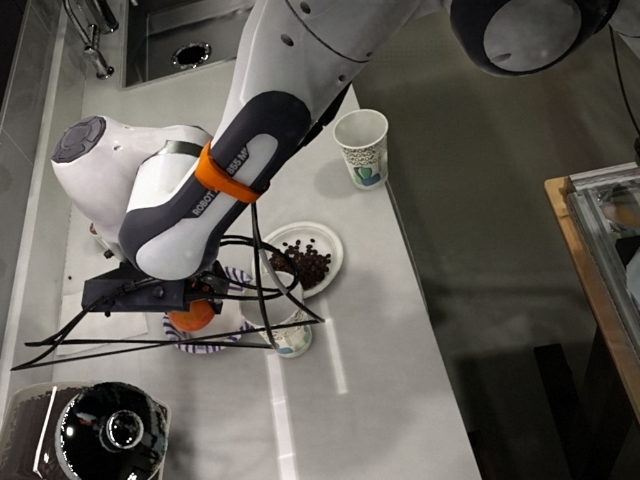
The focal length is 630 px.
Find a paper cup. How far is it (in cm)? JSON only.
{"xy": [356, 133], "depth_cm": 106.3}
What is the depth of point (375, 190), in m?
1.075
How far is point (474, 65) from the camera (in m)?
2.519
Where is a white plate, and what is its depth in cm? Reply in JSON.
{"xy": [334, 244], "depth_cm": 100.8}
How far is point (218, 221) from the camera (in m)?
0.602
